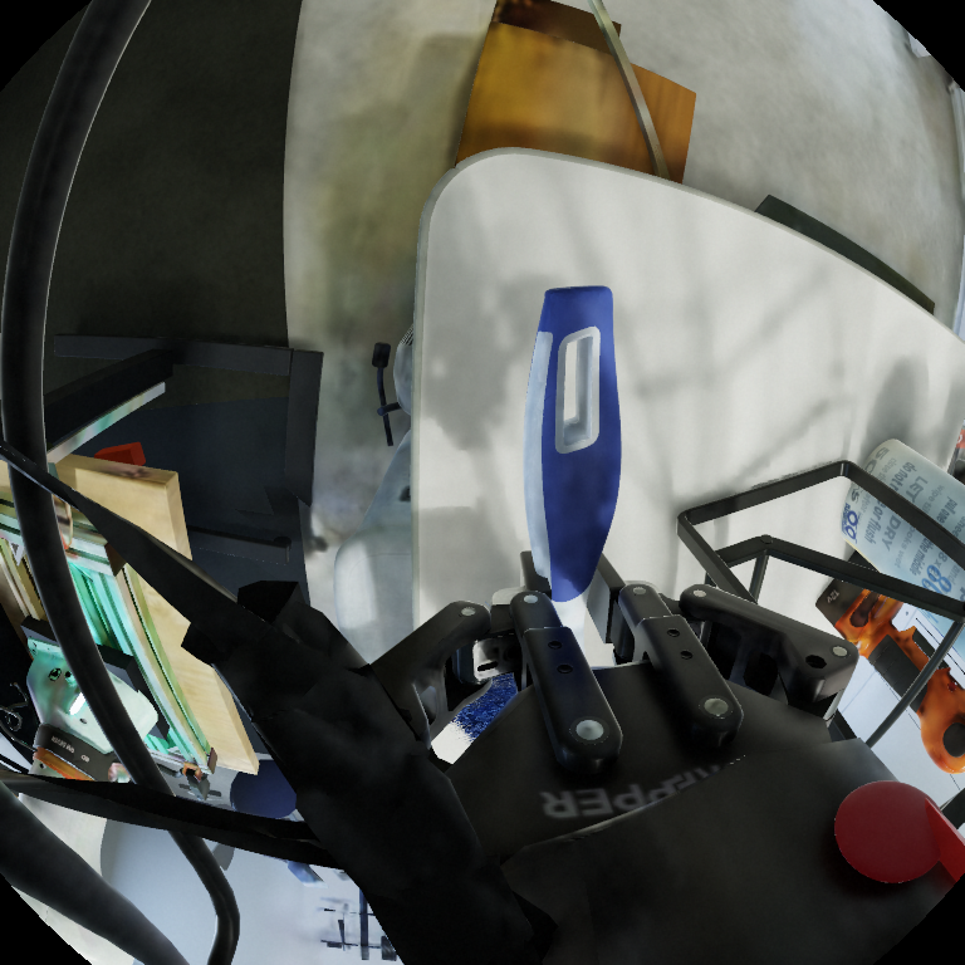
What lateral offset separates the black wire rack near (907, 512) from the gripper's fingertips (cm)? 26.9 cm right.
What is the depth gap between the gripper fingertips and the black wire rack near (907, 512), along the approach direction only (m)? 0.028 m.
